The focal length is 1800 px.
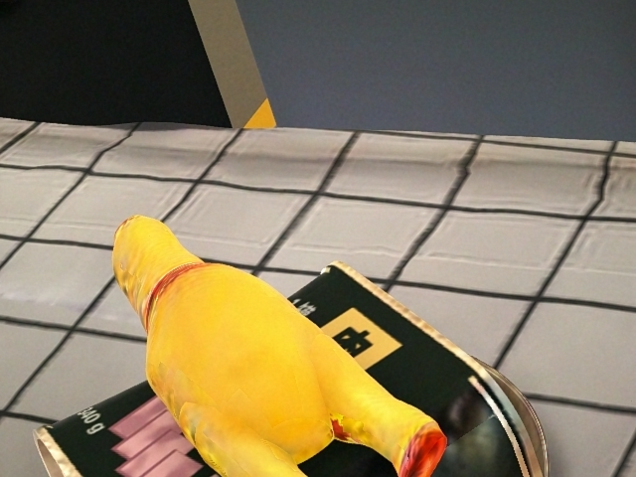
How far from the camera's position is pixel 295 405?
394 millimetres

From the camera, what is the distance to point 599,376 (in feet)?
1.57

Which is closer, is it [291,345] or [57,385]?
[291,345]

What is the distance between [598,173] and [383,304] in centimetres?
13.6

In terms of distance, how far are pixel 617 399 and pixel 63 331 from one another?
0.18 metres

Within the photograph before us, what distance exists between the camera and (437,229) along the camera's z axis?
55.1 centimetres

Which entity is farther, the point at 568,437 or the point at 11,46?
the point at 11,46

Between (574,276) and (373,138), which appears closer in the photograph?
(574,276)

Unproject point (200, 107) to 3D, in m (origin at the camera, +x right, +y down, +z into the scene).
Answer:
(-0.060, -0.067, 0.923)

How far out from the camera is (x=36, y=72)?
808mm

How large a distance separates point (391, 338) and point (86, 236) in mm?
195

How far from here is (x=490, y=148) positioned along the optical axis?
580mm

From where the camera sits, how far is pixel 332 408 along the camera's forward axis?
397 millimetres

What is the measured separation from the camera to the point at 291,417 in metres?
0.39

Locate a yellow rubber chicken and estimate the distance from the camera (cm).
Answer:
(239, 382), 39.6 cm

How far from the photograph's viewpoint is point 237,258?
56.7 centimetres

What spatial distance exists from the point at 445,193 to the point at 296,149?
6.7 cm

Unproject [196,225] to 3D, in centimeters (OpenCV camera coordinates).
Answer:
(-4.0, -0.4, 58.8)
